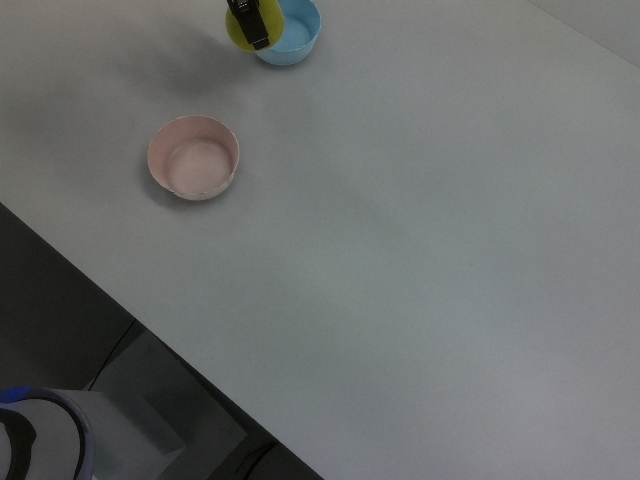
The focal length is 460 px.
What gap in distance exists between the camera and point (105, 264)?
59.9cm

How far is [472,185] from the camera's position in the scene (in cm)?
67.2

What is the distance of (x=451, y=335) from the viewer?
23.54 inches

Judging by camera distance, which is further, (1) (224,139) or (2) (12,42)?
(2) (12,42)

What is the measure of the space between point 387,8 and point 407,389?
0.604 meters

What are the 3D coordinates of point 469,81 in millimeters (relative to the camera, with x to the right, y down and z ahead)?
(236, -250, 734)

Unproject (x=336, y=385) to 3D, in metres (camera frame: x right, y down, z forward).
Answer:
(0.020, 0.178, 0.568)

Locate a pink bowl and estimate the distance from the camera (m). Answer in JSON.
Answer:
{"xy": [195, 170], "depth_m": 0.647}

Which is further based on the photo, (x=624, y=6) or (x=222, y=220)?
(x=624, y=6)

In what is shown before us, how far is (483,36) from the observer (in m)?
0.766

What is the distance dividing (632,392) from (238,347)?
0.501 meters

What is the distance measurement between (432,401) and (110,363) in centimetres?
99.8

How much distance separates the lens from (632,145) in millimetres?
714

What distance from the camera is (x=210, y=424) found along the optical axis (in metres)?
1.226

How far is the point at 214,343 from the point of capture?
57.5cm

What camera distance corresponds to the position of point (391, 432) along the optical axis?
554 millimetres

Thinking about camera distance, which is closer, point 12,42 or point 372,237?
point 372,237

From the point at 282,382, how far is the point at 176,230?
243 millimetres
